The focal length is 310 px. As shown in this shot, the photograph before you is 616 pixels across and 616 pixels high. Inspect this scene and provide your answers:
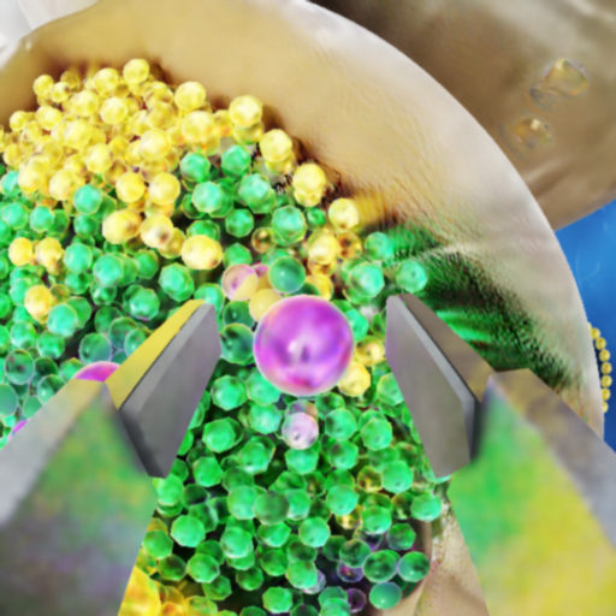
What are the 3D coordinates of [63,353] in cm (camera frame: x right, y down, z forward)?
(-11.1, 2.0, 11.1)

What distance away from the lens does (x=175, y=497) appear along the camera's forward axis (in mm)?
99

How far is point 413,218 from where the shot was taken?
105 millimetres

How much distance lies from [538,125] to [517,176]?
0.132 feet

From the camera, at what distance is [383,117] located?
81 mm

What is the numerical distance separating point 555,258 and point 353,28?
0.284 ft

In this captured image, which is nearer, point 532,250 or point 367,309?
point 532,250

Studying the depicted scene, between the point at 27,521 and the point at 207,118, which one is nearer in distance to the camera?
the point at 27,521

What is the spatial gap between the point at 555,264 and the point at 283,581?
0.18 metres

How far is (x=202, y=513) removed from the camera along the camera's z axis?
10.3cm

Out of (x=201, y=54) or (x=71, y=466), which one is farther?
(x=201, y=54)

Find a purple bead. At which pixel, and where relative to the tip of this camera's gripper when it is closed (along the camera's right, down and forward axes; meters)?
(295, 359), offset (-0.001, 0.008, -0.001)

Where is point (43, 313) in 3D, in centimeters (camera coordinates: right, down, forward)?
(-11.3, 0.2, 10.1)

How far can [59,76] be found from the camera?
0.372ft

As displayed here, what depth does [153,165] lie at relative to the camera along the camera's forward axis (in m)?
0.11

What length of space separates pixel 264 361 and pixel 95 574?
0.06m

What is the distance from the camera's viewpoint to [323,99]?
93 millimetres

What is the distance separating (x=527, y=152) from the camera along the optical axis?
90 millimetres
